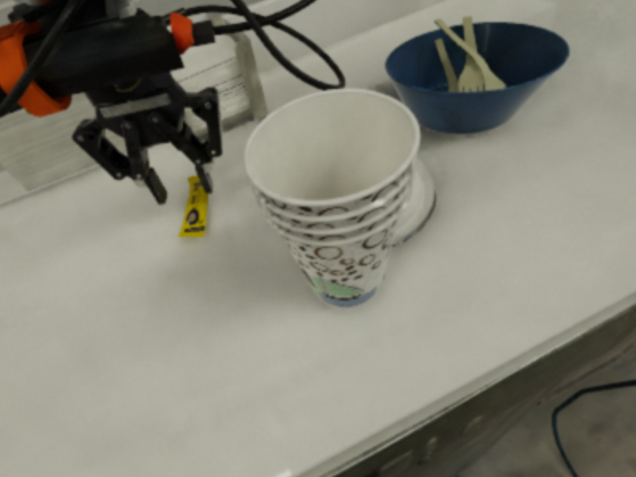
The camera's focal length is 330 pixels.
- farther target (the yellow packet near 190,229, point 34,93): yellow packet near 190,229
- point 488,399 camera distance (cm): 28
- point-to-point distance the yellow packet near 190,229–point 337,245 (cm): 23
